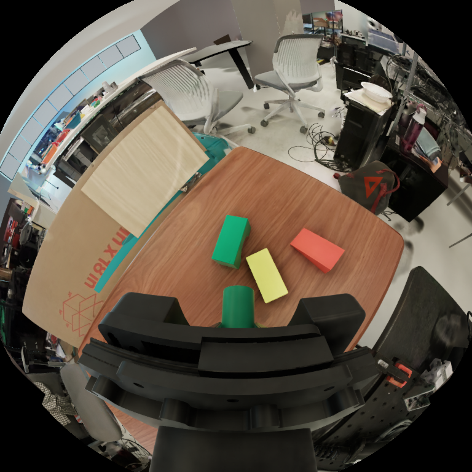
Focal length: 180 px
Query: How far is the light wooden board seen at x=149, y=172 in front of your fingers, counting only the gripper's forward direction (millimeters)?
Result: 201 millimeters
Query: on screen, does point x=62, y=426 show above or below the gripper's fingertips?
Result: Below
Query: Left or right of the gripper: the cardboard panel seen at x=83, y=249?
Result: Left
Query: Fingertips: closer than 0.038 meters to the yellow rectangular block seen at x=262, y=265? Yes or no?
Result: No
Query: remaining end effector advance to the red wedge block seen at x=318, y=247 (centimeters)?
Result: 7.3 centimeters
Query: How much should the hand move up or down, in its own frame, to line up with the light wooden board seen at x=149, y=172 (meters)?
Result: 0.135 meters up
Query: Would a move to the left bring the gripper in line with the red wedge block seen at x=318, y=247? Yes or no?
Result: No
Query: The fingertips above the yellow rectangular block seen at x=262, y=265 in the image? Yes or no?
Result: No
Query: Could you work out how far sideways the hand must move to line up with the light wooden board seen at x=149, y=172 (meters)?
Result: 0.165 meters left
